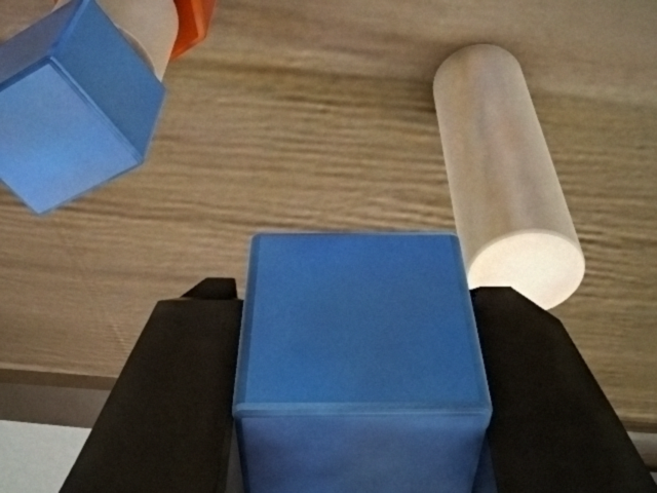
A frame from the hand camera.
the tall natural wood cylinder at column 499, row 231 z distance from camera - 0.184 m
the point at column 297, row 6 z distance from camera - 0.238 m
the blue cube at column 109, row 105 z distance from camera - 0.152 m
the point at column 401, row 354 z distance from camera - 0.090 m
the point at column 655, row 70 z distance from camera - 0.251 m
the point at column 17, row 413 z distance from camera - 0.382 m
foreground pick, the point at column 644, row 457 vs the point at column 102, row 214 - The point at column 102, row 214
